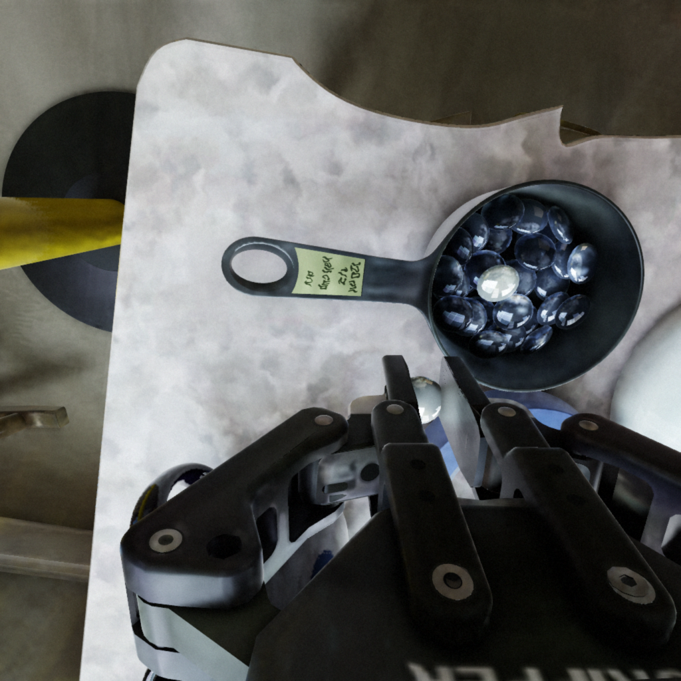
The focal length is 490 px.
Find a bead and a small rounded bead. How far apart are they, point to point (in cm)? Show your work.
Bead: pixel (564, 229), depth ≈ 20.4 cm
Small rounded bead: pixel (491, 286), depth ≈ 20.3 cm
Offset in the image plane ≈ 3.9 cm
Depth offset = 20.4 - 20.3 = 0.1 cm
Straight-line distance = sqrt(offset in the image plane^2 + depth offset^2) = sqrt(3.9^2 + 0.1^2) = 3.9 cm
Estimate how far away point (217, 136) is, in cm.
20.6
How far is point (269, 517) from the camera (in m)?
0.104
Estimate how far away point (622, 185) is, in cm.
22.0
